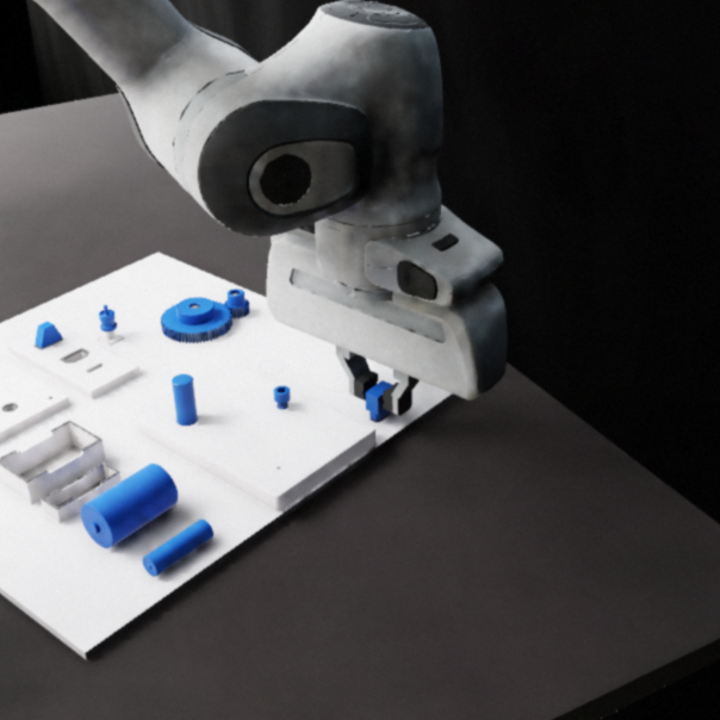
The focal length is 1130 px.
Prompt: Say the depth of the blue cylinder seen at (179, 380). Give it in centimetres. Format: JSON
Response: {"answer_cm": 83.0}

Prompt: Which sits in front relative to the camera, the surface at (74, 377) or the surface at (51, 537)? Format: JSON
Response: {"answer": "surface at (51, 537)"}

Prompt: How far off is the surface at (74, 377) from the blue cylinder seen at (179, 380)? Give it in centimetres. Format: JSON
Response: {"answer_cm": 13.1}

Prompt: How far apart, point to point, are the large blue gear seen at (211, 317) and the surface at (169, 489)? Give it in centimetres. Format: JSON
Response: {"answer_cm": 25.6}

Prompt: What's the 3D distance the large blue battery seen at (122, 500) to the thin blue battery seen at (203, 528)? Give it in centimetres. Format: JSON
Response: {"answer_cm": 5.7}

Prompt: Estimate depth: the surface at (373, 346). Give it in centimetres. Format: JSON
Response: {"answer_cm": 81.5}

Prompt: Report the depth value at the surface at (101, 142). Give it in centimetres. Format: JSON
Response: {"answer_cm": 141.6}

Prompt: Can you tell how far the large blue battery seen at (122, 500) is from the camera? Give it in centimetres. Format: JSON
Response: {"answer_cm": 74.1}

